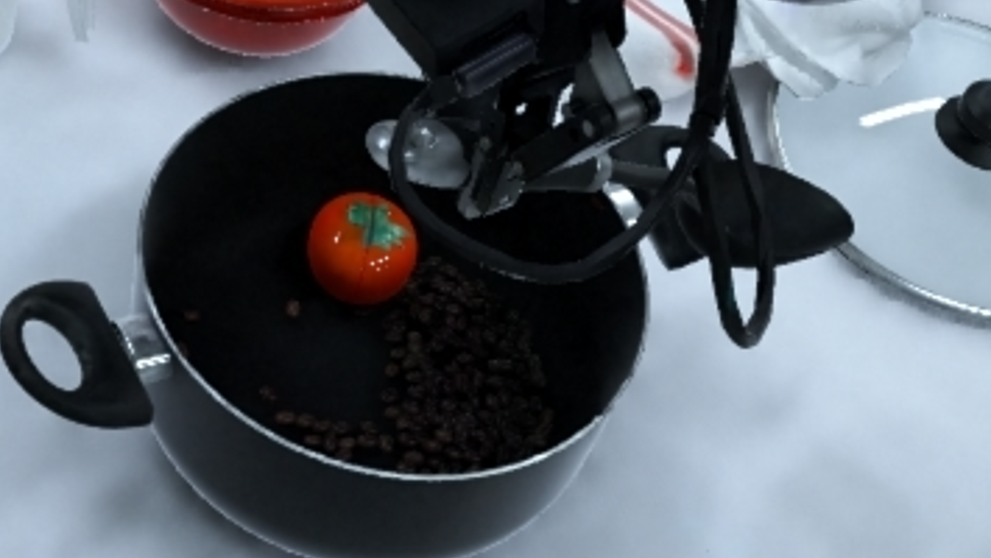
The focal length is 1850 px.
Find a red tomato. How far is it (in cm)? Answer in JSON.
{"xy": [344, 241], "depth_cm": 94.9}
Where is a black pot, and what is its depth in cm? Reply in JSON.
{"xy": [202, 205], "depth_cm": 95.5}
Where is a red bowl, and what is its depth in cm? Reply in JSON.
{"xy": [210, 29], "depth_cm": 103.7}
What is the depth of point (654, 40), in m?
1.08
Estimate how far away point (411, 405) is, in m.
0.94
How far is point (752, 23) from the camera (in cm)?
109.6
